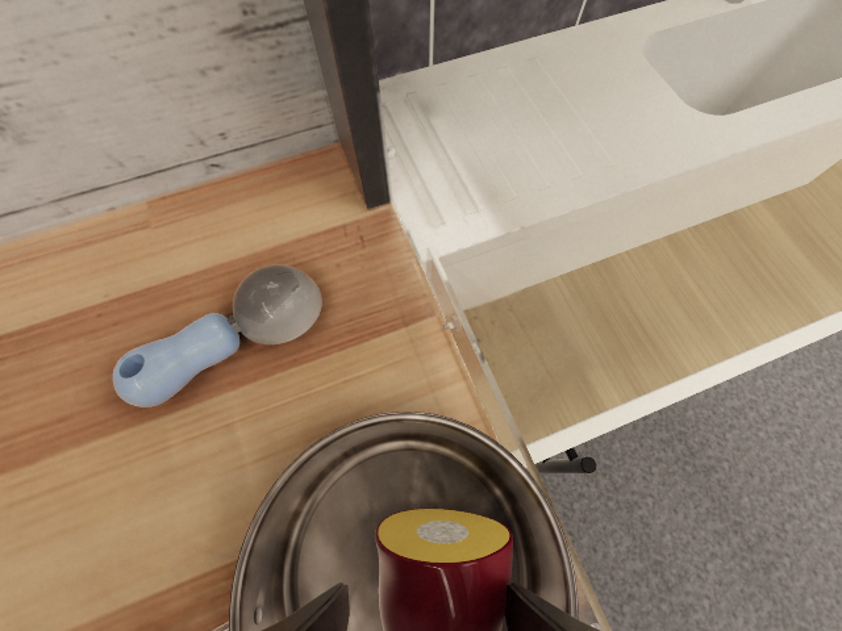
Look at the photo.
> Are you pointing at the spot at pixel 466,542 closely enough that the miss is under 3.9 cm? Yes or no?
yes
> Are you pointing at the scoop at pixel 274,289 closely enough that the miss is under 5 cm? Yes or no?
no
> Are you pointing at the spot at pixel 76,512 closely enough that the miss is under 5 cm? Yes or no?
no
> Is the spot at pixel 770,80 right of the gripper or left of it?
right
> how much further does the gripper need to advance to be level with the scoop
6.9 cm
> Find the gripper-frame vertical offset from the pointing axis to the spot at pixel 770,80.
19.1 cm up
